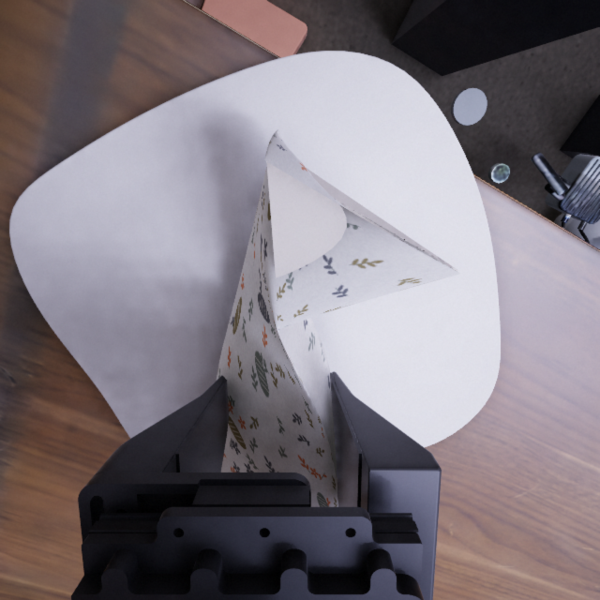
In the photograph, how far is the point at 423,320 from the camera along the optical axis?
0.204 m

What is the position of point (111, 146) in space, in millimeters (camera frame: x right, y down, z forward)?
(-81, -65, 168)

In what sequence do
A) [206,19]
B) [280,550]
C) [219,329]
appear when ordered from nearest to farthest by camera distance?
1. [280,550]
2. [206,19]
3. [219,329]

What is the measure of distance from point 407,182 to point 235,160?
0.250ft

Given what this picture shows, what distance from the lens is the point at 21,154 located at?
0.563 ft

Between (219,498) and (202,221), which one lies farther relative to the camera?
(202,221)

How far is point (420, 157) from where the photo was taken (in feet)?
0.562

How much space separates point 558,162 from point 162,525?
1.217 meters

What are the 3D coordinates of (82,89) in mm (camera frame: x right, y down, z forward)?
(-90, -87, 162)

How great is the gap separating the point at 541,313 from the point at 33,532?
353 millimetres

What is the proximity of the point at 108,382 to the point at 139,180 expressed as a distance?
11.3cm

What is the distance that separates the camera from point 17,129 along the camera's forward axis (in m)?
0.168

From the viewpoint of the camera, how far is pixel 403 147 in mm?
170

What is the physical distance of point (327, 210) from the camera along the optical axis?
10.6 cm

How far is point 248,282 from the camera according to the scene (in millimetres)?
152

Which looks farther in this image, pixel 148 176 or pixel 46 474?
pixel 46 474

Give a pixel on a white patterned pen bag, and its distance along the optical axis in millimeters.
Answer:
[269,427], 159 millimeters

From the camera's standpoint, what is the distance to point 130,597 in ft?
0.289
